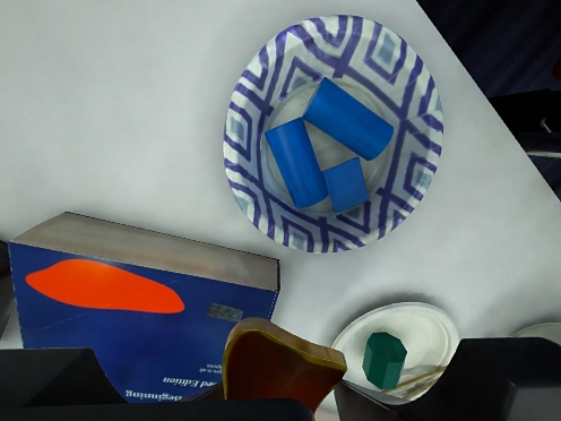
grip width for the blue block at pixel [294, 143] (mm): 27
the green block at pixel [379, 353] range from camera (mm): 237
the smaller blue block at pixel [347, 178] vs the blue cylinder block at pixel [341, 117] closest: blue cylinder block
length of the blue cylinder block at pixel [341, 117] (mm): 61
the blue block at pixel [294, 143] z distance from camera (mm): 155
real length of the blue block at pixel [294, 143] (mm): 59
